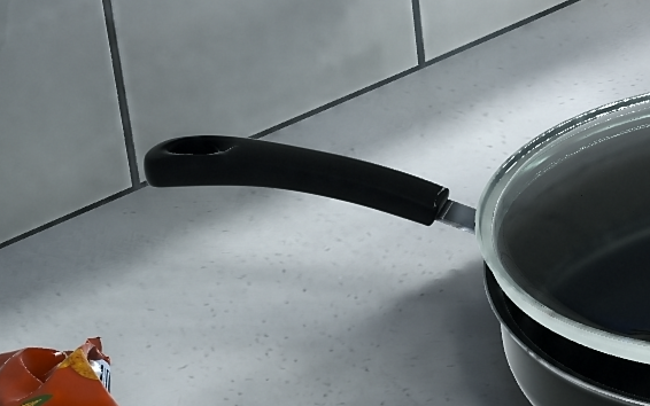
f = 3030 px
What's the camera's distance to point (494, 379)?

1.53 m.

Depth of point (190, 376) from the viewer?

1.56 m.

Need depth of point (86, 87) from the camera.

1.68 m.

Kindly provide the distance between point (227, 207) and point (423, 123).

0.13 m.

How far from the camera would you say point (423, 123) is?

1.76 m.

